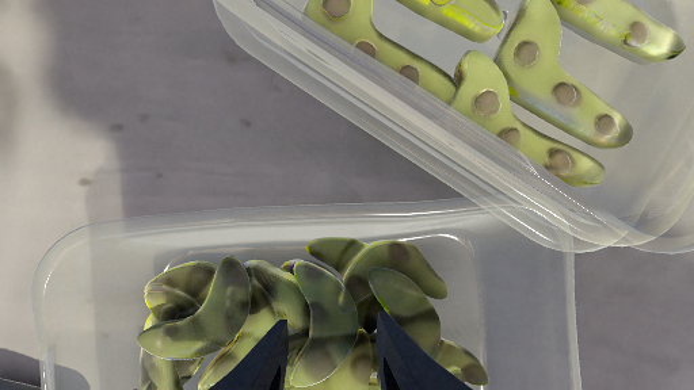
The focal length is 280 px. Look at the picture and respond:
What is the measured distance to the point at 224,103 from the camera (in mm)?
141

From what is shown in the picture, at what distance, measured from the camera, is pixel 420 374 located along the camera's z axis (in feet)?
0.20

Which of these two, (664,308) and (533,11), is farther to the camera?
(664,308)

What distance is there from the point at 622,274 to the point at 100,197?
0.884 ft

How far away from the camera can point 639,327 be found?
14.5 cm

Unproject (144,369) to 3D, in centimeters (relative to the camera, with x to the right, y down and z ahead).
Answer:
(-8.9, 7.6, 12.1)

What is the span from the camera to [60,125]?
5.39 inches

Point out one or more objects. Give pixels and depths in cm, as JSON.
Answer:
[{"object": "green crescent", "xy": [335, 304], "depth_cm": 11.4}]

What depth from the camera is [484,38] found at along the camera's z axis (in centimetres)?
10.8

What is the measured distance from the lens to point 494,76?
0.10 meters

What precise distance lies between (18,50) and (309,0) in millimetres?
154

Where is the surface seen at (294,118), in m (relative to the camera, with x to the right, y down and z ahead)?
(-0.027, -0.039, 0.142)

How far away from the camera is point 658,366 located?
0.473ft

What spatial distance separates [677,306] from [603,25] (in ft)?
0.49

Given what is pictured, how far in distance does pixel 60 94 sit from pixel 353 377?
0.636 ft

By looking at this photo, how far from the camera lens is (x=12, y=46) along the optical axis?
137 millimetres

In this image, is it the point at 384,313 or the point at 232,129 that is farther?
the point at 232,129
